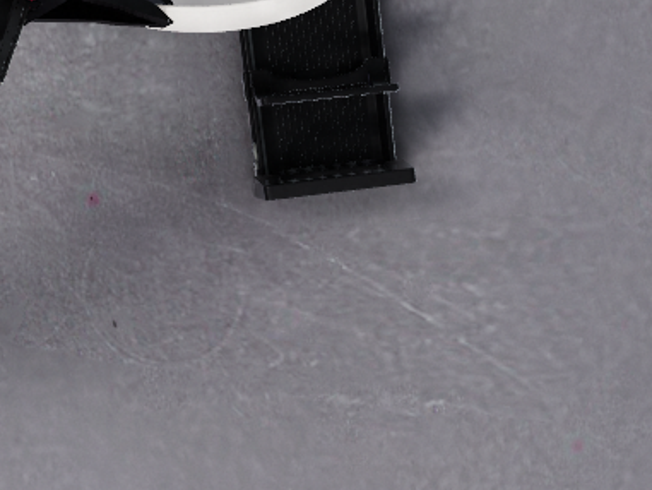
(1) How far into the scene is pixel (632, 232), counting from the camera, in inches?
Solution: Depth: 35.2 inches.
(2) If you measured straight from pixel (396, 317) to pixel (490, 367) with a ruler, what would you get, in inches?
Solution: I get 3.6 inches.
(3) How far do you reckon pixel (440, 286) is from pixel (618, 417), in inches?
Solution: roughly 7.8 inches
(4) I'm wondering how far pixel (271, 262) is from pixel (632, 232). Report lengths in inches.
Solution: ~12.1 inches
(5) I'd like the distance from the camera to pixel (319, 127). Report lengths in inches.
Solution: It's roughly 32.8 inches from the lens.
